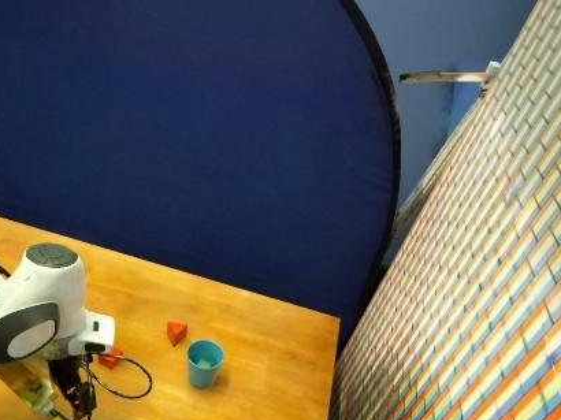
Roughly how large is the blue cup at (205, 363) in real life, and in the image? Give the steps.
True span ≈ 10.5 cm
Opposite edges: (205, 339), (205, 389)
Apparent span = 389 - 339 = 50 px
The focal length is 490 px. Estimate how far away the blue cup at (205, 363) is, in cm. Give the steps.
Depth = focal length * true span / apparent span = 490 * 10.5 / 50 = 102.9 cm
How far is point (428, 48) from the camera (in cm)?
160.7
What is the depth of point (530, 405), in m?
0.480
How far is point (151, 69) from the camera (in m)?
1.227
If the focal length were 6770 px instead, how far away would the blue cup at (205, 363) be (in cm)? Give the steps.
Depth = focal length * true span / apparent span = 6770 * 10.5 / 50 = 1421.7 cm
